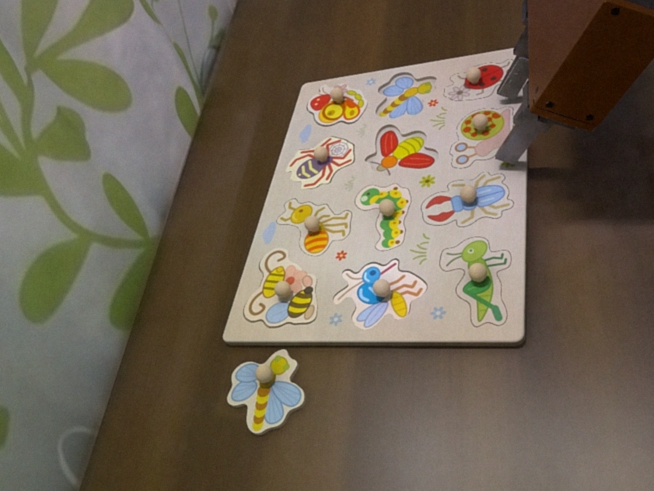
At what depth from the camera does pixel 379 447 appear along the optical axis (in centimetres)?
39.8

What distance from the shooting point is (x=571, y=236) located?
0.439 metres

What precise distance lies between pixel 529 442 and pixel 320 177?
0.935 ft

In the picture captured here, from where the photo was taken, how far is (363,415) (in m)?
0.414

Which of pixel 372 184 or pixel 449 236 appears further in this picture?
pixel 372 184

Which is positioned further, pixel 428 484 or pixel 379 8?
pixel 379 8

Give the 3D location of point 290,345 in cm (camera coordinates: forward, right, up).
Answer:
(46.7, -2.7, -7.3)

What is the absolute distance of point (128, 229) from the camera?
548 millimetres

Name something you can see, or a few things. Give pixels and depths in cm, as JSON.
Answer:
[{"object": "puzzle board", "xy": [403, 99], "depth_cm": 58.4}]

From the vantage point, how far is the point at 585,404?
36.9 centimetres

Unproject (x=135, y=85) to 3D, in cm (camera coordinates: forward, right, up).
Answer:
(57.4, -17.2, 14.4)

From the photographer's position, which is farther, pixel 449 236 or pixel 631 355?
pixel 449 236

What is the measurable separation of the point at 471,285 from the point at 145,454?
26.2 centimetres

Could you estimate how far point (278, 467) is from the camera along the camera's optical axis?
0.414 metres

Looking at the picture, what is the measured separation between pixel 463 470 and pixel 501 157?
23.3cm

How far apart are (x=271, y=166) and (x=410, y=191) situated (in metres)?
0.153

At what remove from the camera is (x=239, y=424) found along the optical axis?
1.456ft

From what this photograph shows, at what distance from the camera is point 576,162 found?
1.564 ft
